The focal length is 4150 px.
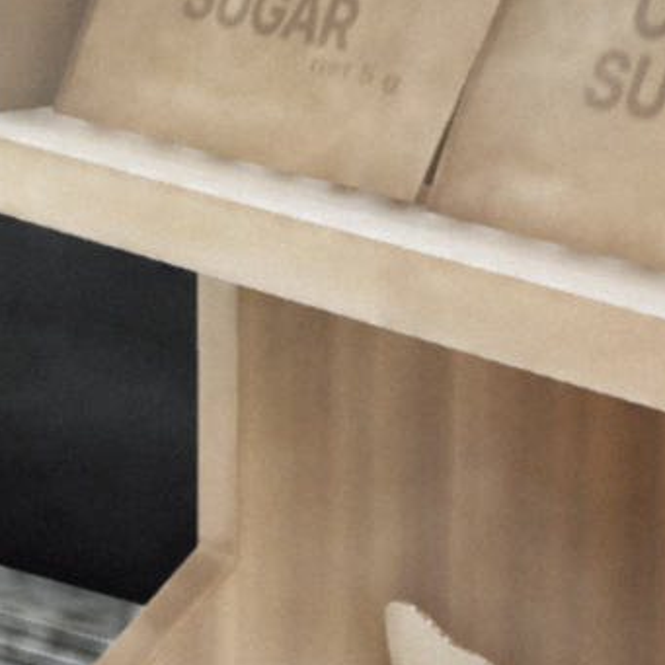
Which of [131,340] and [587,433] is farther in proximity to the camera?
[131,340]

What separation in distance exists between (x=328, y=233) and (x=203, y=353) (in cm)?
9.3

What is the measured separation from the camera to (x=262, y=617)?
0.496 metres

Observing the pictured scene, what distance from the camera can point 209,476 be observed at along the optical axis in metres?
0.494

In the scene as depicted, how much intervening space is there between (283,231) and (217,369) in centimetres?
8.5

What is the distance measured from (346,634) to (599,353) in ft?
0.459

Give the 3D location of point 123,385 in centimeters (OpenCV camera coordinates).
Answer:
(-3.1, 0.8, 61.8)

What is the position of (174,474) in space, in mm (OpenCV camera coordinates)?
(-23, 21, 613)

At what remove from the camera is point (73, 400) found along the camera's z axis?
62.6 centimetres

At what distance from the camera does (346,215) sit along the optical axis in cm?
40.6

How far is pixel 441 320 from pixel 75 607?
242 mm

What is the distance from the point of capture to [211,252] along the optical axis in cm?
41.6

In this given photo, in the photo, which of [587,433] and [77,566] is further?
[77,566]

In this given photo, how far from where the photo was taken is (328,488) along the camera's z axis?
1.636ft

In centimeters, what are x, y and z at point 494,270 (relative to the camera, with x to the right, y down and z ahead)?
(1.5, -0.6, 38.3)

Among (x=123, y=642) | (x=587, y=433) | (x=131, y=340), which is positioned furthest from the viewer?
(x=131, y=340)

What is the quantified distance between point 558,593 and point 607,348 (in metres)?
0.159

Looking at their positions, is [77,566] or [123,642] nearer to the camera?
[123,642]

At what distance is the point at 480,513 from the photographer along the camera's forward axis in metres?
0.515

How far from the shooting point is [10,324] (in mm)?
632

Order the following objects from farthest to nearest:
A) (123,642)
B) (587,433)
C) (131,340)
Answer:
(131,340) → (587,433) → (123,642)

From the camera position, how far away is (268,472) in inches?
19.39

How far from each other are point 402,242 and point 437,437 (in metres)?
0.116
